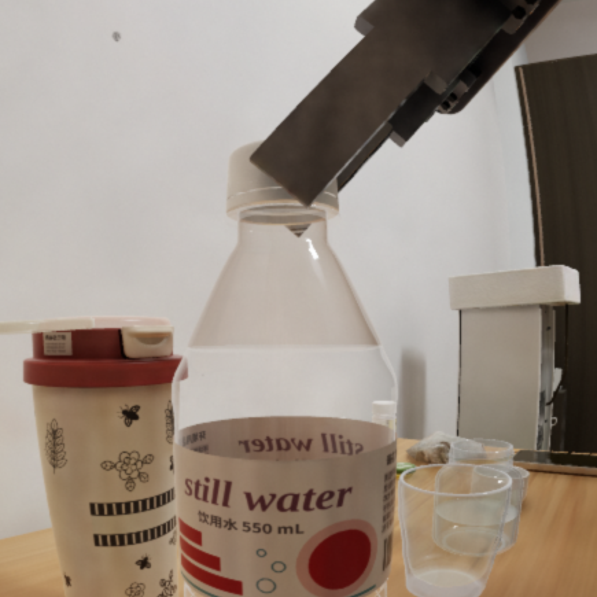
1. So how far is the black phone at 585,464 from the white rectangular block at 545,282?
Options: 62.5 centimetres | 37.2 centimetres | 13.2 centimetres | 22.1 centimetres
37.2 centimetres
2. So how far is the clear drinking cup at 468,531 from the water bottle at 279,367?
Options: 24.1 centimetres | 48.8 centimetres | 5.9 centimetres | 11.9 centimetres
24.1 centimetres
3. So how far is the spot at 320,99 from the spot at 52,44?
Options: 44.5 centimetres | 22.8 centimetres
44.5 centimetres
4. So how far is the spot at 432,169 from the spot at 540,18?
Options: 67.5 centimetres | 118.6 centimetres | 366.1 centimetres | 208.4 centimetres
118.6 centimetres
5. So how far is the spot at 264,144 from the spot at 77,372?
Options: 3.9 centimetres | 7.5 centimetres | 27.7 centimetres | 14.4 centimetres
14.4 centimetres
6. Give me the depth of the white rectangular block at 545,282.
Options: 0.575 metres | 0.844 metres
0.844 metres
